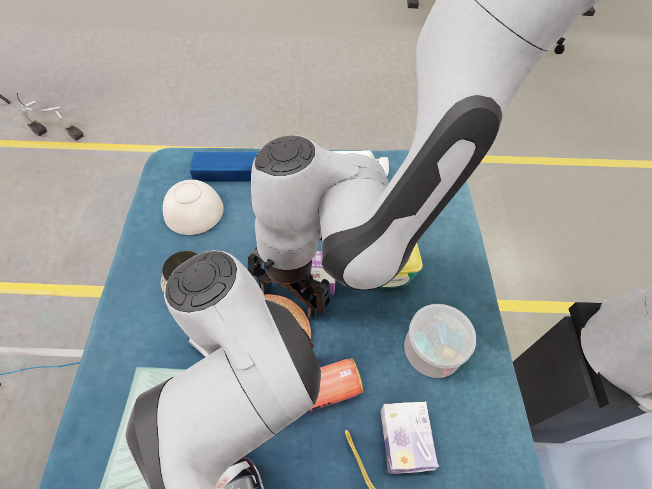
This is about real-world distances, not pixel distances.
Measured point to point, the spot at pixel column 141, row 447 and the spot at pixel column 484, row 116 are 39.9 centimeters apart.
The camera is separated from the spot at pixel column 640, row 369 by 61.5 centimeters.
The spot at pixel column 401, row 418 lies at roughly 61.0 centimeters from the camera.
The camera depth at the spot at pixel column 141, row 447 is 34.3 centimeters.
